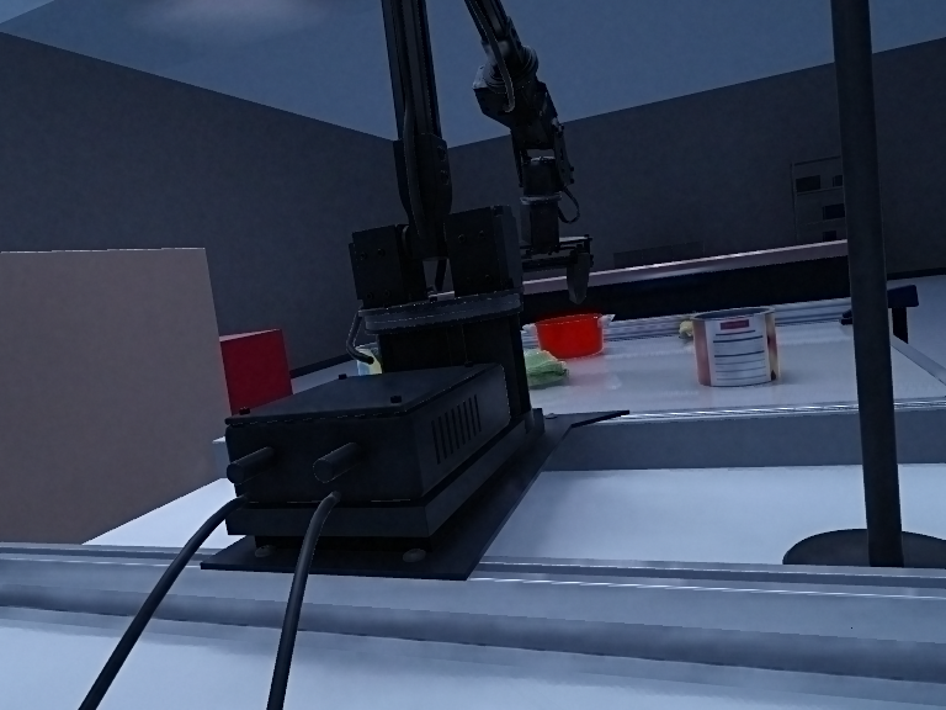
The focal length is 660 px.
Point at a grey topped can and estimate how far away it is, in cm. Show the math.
Position in the image: (750, 358)
Edge pixels: (733, 319), (739, 386)
Size in pixels = √((739 − 733)² + (386 − 319)²) = 67 px
Real size ≈ 5.6 cm
Depth = focal length × real size / size in pixels = 660 × 5.6 / 67 = 55.2 cm
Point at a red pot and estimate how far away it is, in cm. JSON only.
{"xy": [572, 334], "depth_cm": 81.4}
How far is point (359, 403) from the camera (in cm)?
26.8
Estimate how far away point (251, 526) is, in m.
0.278
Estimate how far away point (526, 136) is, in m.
0.615
